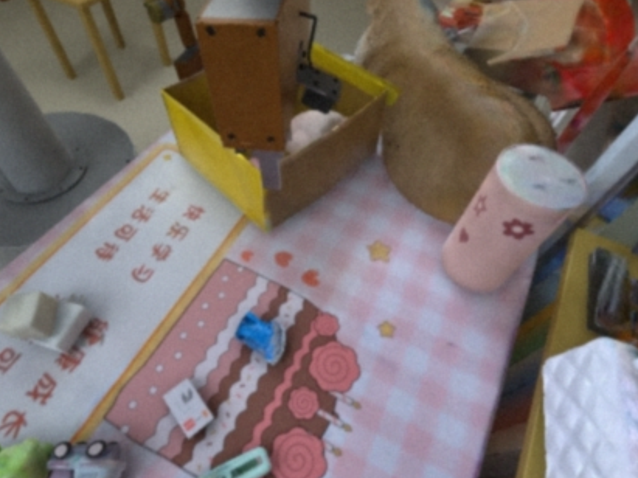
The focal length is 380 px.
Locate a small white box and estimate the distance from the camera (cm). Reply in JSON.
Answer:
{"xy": [179, 398], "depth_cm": 37.0}

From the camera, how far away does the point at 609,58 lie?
683mm

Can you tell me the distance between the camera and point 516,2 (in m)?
0.850

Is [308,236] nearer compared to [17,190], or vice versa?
[308,236]

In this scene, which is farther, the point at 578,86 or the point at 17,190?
the point at 17,190

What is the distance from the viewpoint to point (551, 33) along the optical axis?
2.366 feet

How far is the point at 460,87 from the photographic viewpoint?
0.530 m

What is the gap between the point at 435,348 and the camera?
0.437 metres

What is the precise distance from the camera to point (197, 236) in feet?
1.637

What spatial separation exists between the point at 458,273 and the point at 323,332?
7.05 inches

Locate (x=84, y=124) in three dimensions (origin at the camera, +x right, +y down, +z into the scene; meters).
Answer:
(-0.750, -0.365, 1.159)

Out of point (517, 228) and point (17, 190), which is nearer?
point (517, 228)

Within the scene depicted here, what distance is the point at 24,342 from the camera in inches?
15.81

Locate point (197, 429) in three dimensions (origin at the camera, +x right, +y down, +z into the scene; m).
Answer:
(-0.116, 0.182, 0.356)

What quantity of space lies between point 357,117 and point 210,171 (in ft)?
0.701

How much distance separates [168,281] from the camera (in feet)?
1.502

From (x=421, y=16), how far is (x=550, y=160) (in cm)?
37.8

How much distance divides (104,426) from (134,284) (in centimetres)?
15.8
